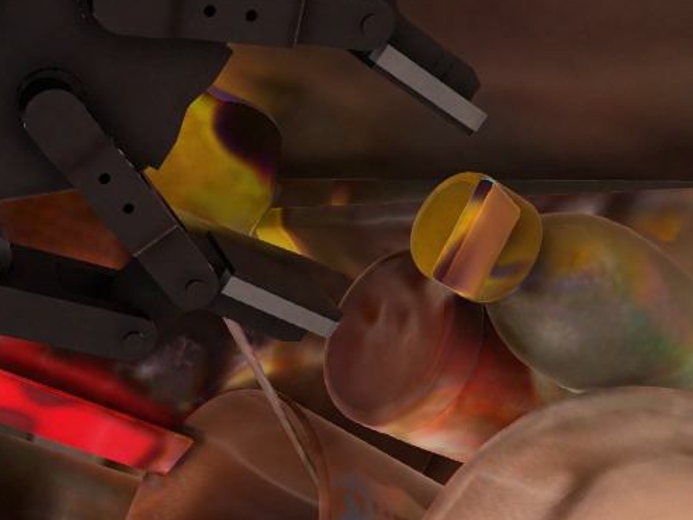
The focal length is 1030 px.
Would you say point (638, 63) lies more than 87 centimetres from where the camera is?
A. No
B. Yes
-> A
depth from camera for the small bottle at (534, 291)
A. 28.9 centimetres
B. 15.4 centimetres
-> A
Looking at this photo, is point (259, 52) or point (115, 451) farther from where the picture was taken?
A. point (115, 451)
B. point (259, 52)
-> B
